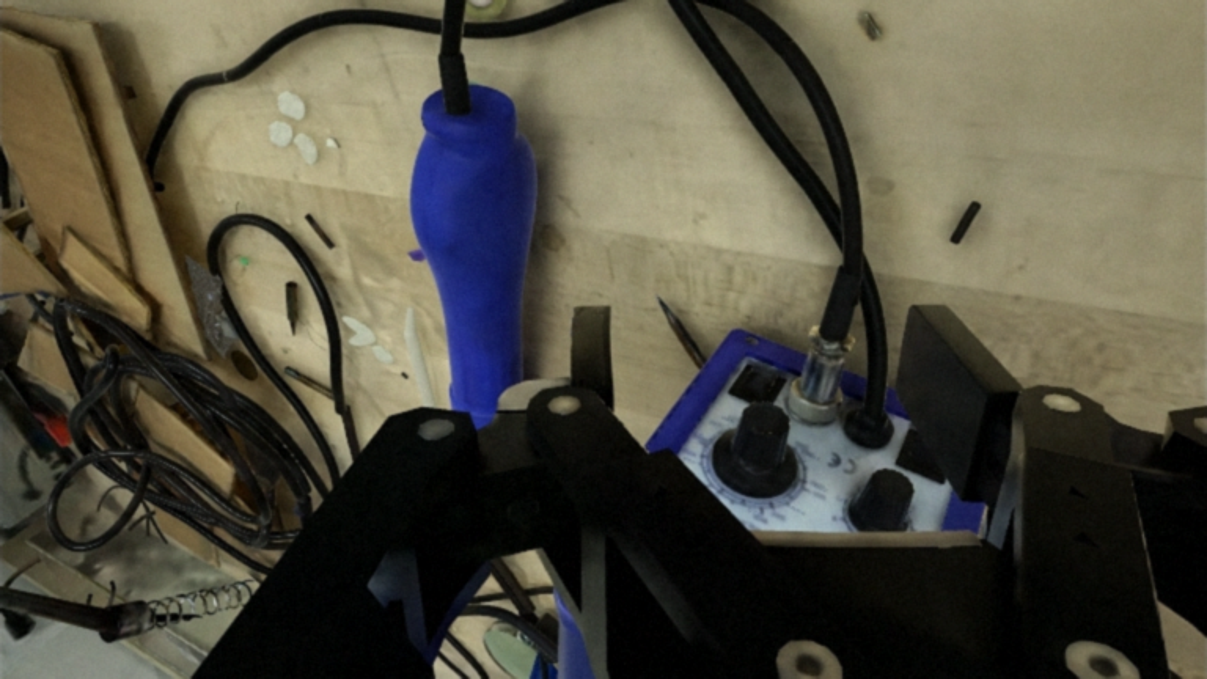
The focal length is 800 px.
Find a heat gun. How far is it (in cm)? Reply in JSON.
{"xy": [475, 154], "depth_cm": 27.3}
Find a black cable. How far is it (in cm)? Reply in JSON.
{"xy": [789, 150], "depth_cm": 25.0}
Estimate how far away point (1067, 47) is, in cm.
20.5
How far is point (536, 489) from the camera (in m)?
0.116
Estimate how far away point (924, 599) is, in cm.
8.7
